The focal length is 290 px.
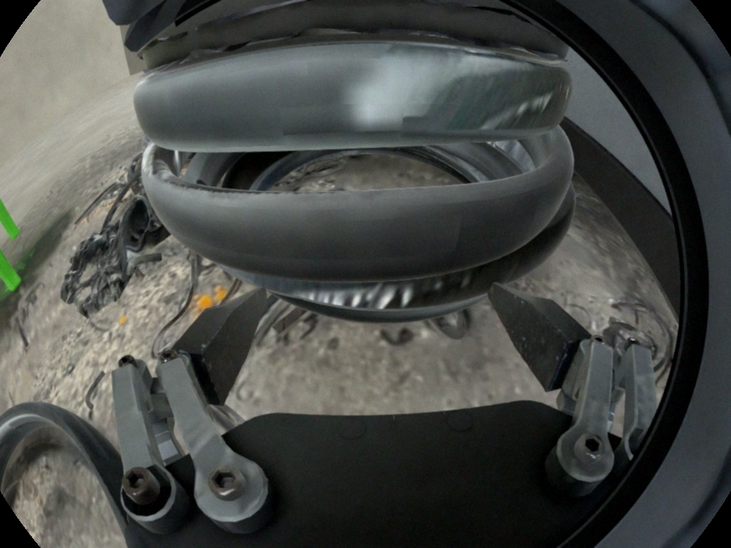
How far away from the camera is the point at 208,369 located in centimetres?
7.0

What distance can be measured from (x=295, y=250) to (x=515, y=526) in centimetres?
8.1

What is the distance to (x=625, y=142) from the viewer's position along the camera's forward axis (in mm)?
175

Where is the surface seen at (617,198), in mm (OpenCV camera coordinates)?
(235, -71, 196)

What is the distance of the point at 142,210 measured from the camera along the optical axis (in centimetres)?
25.5

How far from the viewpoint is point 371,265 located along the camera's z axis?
87 millimetres

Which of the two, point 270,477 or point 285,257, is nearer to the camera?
point 270,477

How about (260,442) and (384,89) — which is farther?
(384,89)

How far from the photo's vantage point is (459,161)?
0.31 metres

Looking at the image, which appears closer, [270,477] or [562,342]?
[270,477]

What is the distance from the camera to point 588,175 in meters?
0.23

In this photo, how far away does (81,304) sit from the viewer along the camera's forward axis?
18.8 centimetres

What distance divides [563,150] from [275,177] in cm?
27.7

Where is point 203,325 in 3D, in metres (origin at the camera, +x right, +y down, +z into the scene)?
(-0.051, 0.016, 0.082)

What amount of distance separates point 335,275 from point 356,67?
62 mm

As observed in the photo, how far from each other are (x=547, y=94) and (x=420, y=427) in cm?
11.7

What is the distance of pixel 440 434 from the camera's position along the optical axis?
0.147 feet
